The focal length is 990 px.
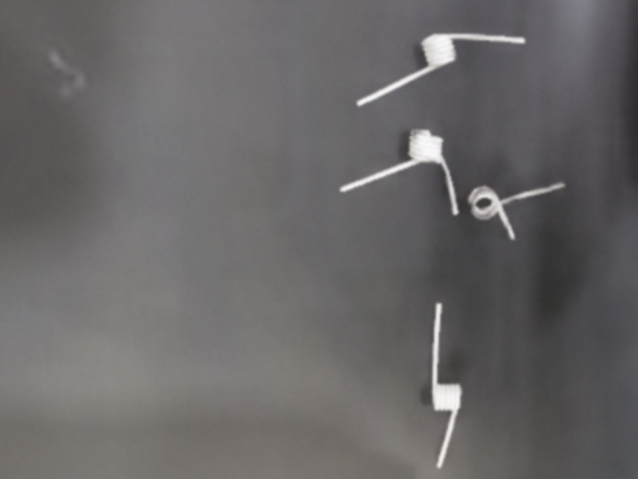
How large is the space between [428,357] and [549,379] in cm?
1.8

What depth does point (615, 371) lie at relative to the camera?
14.3 centimetres

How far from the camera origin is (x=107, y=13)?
5.34 inches

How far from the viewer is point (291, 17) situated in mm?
134

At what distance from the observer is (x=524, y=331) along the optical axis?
143 mm

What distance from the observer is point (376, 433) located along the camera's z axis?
14.8 cm

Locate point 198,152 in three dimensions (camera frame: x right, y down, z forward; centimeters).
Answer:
(-1.7, -1.2, 14.0)

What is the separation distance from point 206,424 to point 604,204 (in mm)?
67

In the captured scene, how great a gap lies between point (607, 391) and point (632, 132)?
3.9 centimetres

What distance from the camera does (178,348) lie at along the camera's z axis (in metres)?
0.147

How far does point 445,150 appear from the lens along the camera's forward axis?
0.449ft

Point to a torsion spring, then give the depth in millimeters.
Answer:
[431,150], 132 millimeters

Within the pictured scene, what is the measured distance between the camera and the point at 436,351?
0.143 metres

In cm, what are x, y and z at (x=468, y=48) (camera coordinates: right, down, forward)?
(2.0, -2.6, 13.3)
